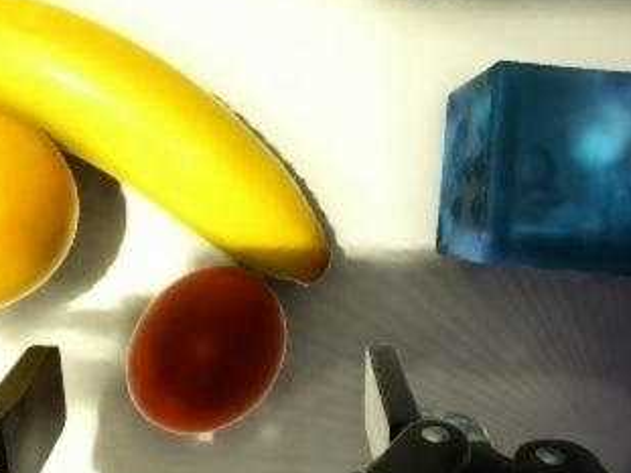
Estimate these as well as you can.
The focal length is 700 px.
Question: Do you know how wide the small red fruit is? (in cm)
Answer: Something like 5.1 centimeters.

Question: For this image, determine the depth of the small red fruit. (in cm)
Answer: About 18.8 centimeters from the camera.

